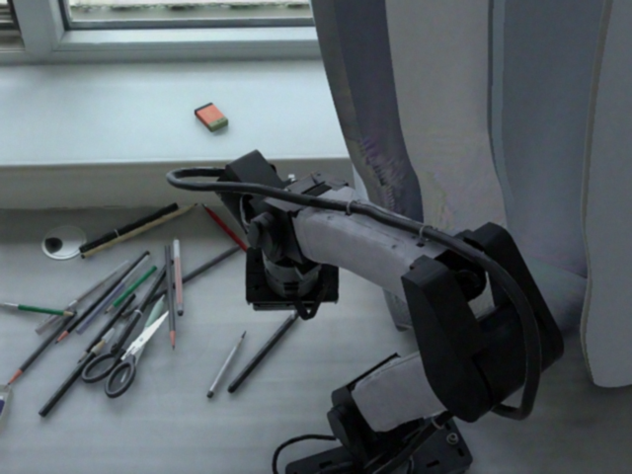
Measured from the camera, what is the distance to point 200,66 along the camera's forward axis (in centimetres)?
137.8

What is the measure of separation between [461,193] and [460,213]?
0.108ft

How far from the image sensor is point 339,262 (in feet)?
2.845

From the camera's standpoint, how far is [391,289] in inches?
31.90

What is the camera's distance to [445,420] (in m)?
0.907

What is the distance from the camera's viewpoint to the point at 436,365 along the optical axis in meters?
0.757

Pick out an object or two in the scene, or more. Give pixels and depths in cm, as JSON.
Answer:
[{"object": "white cable grommet", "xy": [73, 238], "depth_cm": 130.8}, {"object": "black pen", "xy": [131, 227], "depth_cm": 131.3}, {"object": "black-handled scissors", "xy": [146, 335], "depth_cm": 119.1}]

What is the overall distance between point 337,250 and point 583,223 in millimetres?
258

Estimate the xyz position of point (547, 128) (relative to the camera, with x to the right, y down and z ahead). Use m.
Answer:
(0.224, -0.105, 0.959)

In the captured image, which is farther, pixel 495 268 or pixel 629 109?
pixel 629 109

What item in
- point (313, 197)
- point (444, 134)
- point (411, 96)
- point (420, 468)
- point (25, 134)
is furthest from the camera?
point (25, 134)

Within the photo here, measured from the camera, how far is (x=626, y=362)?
1148mm

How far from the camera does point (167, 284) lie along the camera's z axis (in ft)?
4.051

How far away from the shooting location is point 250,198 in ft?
3.217

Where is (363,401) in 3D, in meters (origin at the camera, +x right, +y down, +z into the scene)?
(0.046, 0.158, 0.954)

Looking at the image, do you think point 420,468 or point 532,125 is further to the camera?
point 420,468

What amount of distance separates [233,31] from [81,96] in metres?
0.228

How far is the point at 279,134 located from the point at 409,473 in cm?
47.3
